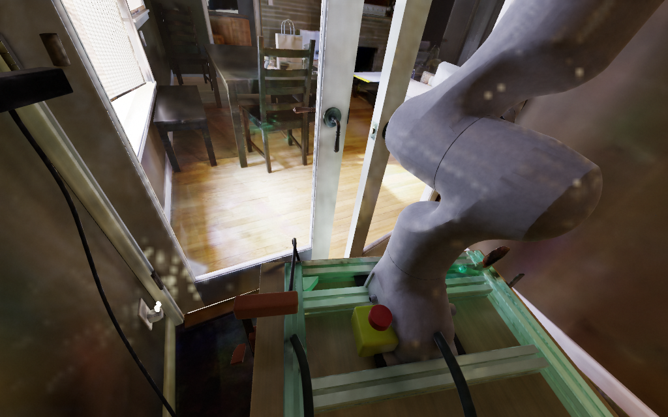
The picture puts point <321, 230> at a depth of 118.2 cm.
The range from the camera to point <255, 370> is 39.7 cm.
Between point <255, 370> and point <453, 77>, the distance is 51.9 cm.
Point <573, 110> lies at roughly 98.4 cm from the camera.
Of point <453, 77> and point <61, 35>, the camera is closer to point <453, 77>.
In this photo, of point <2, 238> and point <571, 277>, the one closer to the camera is point <2, 238>.
